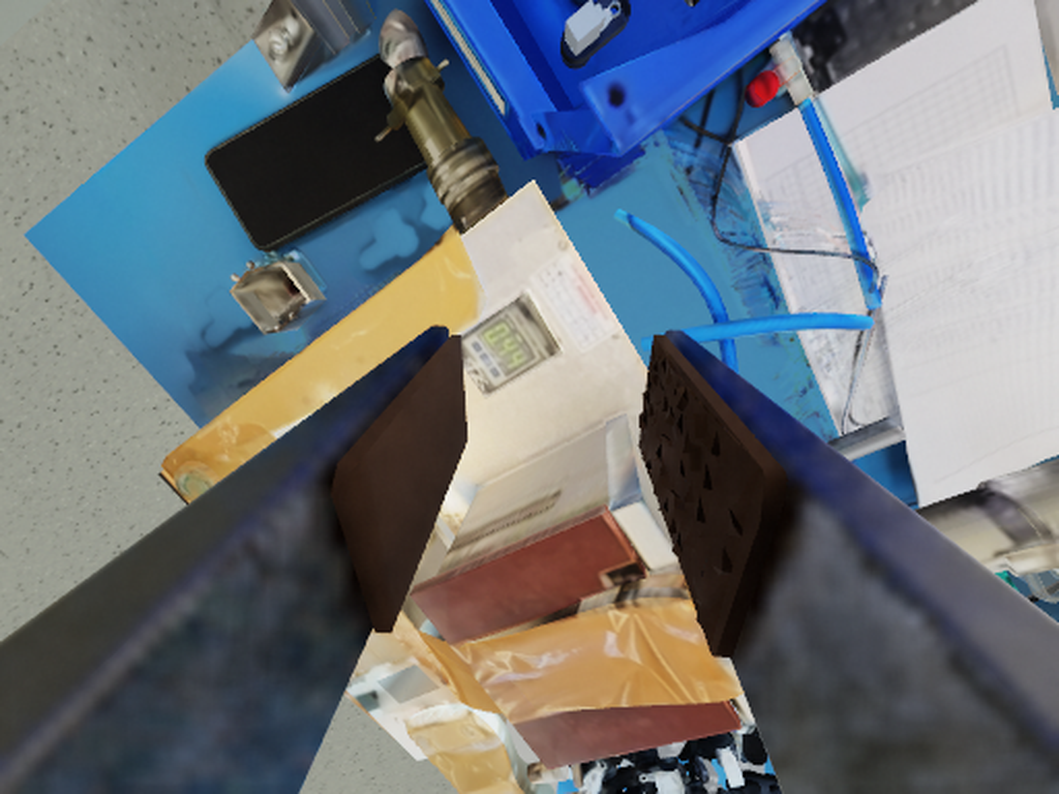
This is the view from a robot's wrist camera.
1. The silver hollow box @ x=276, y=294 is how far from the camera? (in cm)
About 34.2 cm from the camera.
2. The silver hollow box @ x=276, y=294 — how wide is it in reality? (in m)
The silver hollow box @ x=276, y=294: about 0.056 m.
